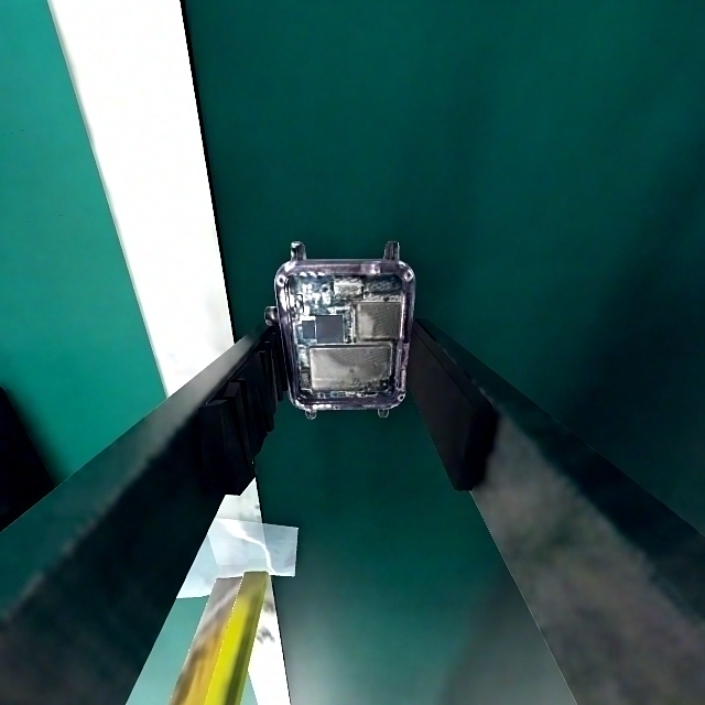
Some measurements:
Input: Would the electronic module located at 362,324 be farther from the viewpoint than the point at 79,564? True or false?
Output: true
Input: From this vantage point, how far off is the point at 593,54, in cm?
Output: The depth is 8.1 centimetres.
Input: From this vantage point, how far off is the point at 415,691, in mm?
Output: Somewhere near 289 millimetres.
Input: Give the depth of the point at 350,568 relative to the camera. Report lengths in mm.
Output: It's about 190 millimetres away.
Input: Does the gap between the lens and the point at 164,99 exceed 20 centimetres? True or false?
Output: false
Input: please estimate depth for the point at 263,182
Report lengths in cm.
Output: The depth is 9.2 centimetres.
